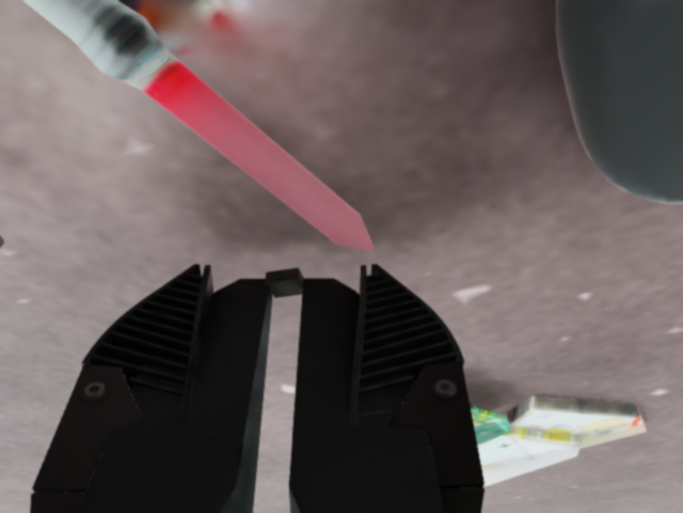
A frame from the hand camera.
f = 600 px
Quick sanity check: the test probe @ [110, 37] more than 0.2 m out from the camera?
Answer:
no
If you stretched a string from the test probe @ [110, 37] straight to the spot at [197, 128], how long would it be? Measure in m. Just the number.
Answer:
0.023
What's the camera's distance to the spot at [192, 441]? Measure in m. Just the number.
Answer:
0.115
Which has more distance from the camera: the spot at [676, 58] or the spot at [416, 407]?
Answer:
spot at [416, 407]
